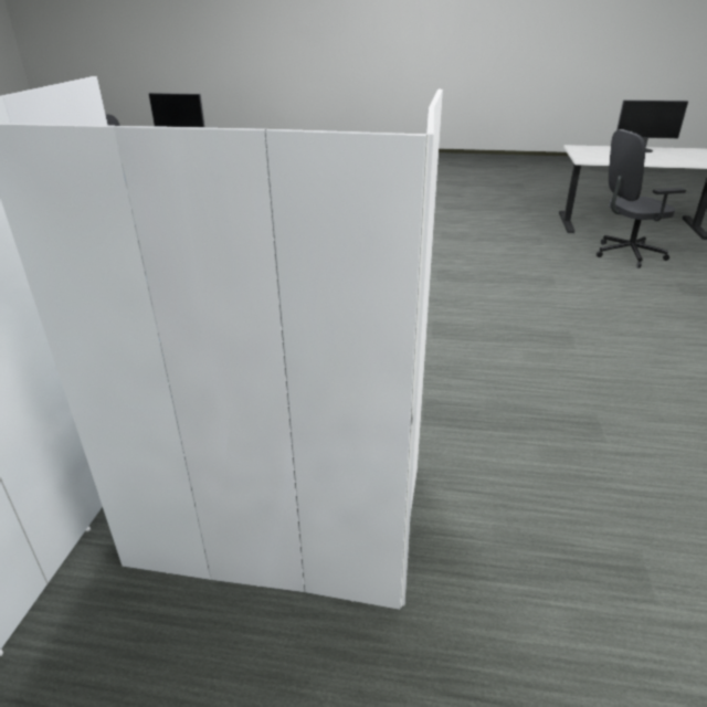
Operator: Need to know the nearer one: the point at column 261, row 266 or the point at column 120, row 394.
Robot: That's the point at column 261, row 266.
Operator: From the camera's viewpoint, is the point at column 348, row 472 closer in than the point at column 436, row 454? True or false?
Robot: True.
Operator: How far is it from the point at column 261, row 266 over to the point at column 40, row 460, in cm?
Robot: I get 138 cm.
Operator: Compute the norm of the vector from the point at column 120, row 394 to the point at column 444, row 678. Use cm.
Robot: Around 152 cm, point to point.
